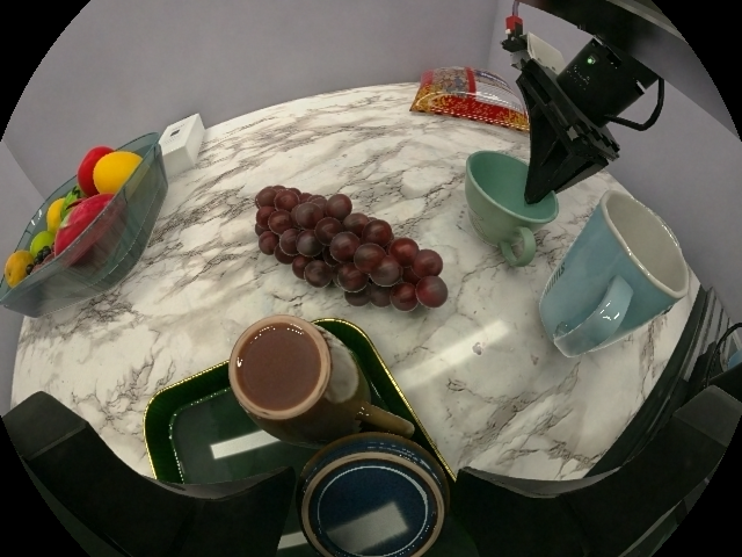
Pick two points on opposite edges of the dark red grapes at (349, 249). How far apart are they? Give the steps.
Physical size ≈ 6.1 cm
Opposite edges: (327, 285), (370, 217)
Size in pixels = √((370 − 327)² + (285 − 217)²) = 80 px
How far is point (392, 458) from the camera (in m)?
0.080
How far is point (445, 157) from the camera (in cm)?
32.6
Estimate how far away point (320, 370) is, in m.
0.093
